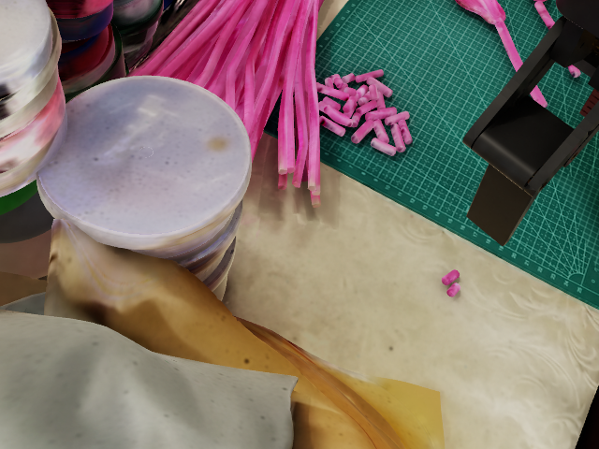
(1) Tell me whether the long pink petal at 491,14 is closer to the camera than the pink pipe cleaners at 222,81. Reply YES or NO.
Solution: NO.
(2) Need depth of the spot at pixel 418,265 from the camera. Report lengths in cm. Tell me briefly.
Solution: The spot at pixel 418,265 sits about 46.1 centimeters away.
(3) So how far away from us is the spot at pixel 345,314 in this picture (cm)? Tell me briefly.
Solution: About 43.4 centimeters.
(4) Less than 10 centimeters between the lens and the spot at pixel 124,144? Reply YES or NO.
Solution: NO.
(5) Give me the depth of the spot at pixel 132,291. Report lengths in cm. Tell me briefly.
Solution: I'd say 30.6 centimeters.
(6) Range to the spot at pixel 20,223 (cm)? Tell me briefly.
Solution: It's about 35.7 centimeters away.
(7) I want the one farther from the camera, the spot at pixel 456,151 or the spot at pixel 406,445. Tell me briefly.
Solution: That would be the spot at pixel 456,151.
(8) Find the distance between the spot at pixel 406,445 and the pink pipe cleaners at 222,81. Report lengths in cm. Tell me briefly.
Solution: Around 25.6 centimeters.
